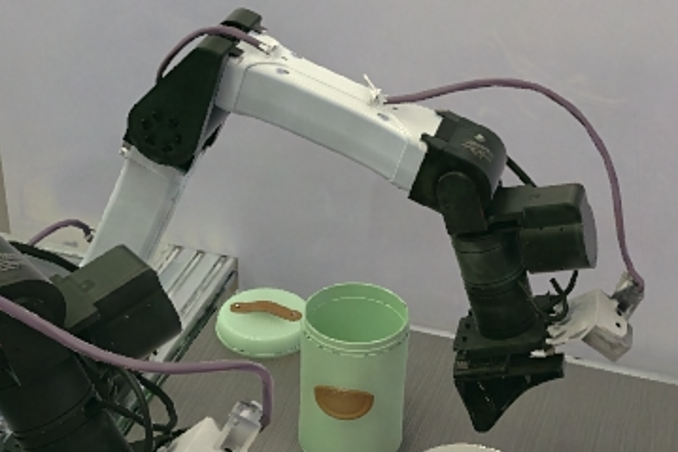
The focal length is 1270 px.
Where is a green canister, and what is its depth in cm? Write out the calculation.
Location: (357, 392)
Endpoints: (300, 376), (404, 378)
Span in pixels = sqrt((404 - 300)^2 + (378 - 376)^2) = 104 px
Actual span: about 10.1 cm
Depth = focal length * actual span / span in pixels = 1270 * 10.1 / 104 = 123.3 cm
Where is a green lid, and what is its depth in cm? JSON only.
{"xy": [237, 326], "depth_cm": 142.1}
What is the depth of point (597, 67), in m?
1.333
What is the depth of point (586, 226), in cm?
106.6
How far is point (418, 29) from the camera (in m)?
1.356
